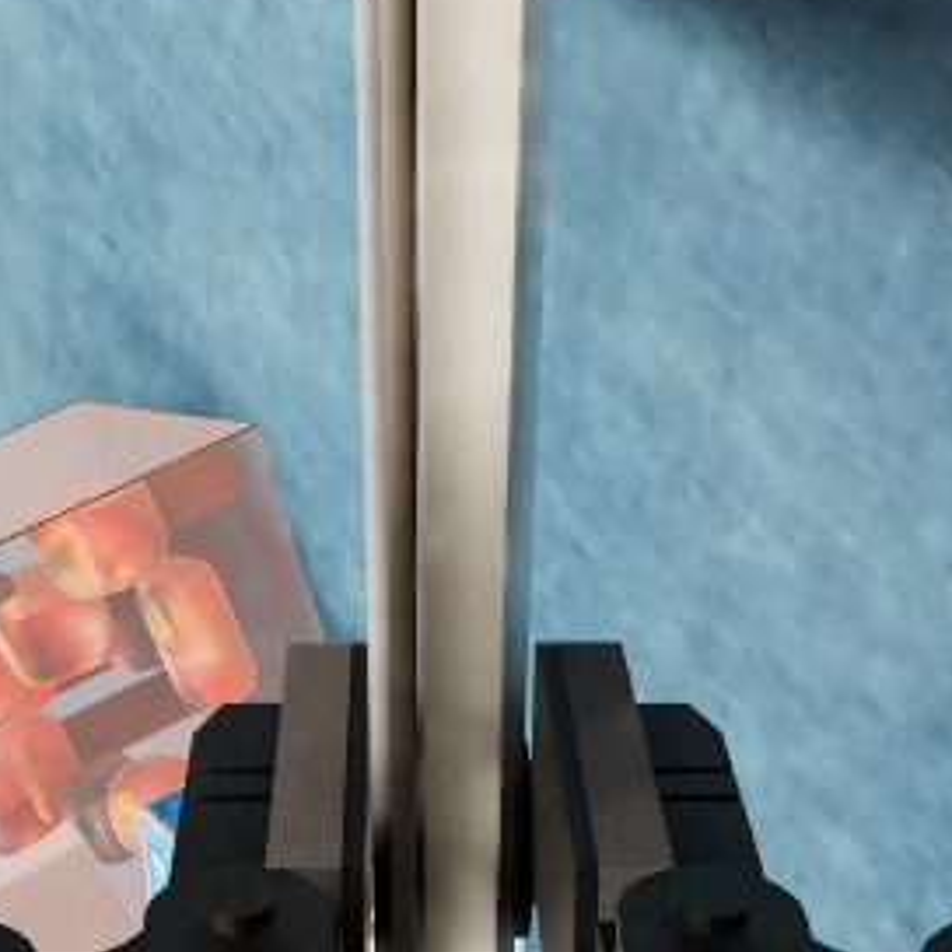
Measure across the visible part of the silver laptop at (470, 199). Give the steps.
Actual span ≈ 1.1 cm
Opposite edges: (357, 199), (546, 199)
Span in the image = 546 − 357 = 189 px
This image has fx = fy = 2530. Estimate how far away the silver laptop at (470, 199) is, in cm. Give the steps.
Distance = focal length × actual span / span in the image = 2530 × 1.1 / 189 = 14.7 cm
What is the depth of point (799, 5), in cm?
30.7
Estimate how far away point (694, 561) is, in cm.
37.2
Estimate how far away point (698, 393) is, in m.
0.355
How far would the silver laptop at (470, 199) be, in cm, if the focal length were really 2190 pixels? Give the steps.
Distance = focal length × actual span / span in the image = 2190 × 1.1 / 189 = 12.7 cm
